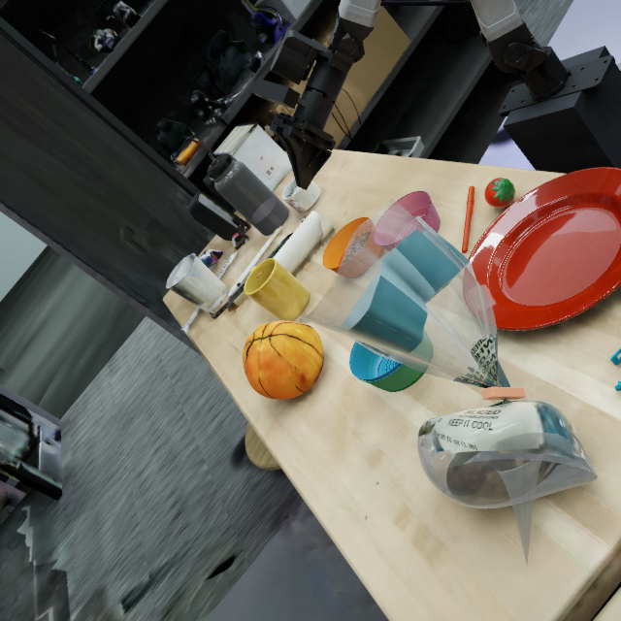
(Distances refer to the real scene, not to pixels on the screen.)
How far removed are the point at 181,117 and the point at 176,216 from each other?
61.0 cm

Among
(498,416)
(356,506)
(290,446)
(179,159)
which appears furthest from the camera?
(179,159)

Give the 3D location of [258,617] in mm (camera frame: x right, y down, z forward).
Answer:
(-183, 1083, 2264)

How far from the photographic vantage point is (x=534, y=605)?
0.581m

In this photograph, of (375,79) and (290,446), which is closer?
(290,446)

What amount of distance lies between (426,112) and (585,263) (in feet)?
7.303

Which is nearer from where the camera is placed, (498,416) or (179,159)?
(498,416)

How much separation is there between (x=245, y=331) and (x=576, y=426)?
0.809 meters

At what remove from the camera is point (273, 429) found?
1.053m

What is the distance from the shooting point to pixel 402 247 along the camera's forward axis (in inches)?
25.88

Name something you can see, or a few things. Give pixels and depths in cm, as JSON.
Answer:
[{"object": "orange pumpkin", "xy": [286, 365], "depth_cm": 99.9}, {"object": "white paper roll", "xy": [318, 227], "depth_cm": 133.1}, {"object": "small red toy fruit", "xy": [495, 194], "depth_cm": 94.8}, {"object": "grey water bottle", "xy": [269, 217], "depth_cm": 154.2}, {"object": "yellow mug", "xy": [281, 298], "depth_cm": 119.4}, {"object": "whitish grey cup", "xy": [208, 291], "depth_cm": 151.1}]

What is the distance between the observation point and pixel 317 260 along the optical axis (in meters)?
1.313

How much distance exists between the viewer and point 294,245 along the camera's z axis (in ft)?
4.357

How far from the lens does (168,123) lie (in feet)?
7.374

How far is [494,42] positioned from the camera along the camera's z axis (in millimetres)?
1013

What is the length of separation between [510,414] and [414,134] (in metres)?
2.367

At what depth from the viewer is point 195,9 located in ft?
8.130

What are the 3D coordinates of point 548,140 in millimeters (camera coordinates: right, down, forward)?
(408, -292, 1099)
